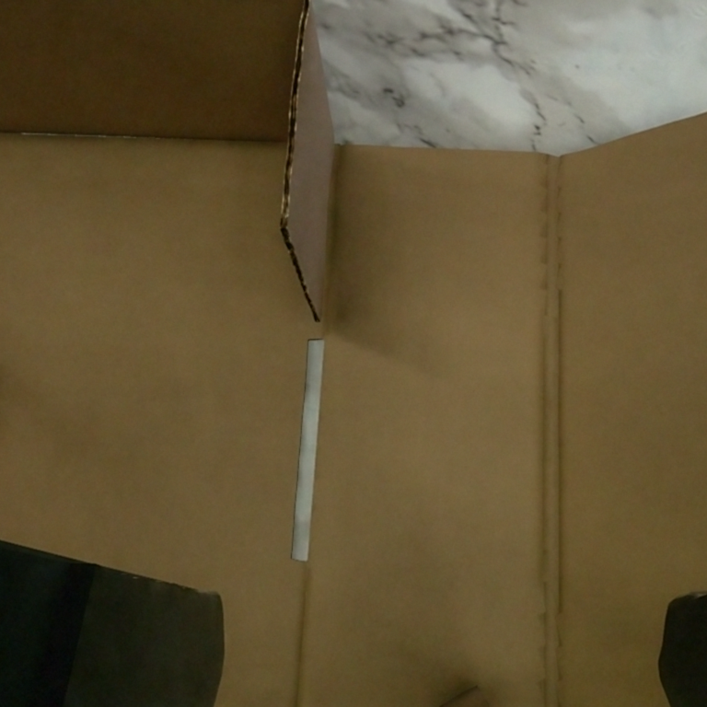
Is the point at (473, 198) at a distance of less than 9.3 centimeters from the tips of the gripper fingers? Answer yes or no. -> No.
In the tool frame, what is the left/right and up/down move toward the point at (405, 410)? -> Left 0.5 centimeters and down 1.9 centimeters.
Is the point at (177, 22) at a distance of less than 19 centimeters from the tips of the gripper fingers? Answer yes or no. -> Yes.
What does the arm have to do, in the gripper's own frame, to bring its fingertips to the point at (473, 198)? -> Right 1.5 centimeters, up 3.4 centimeters and forward 13.0 centimeters.
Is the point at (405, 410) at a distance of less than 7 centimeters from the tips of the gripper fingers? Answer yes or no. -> No.
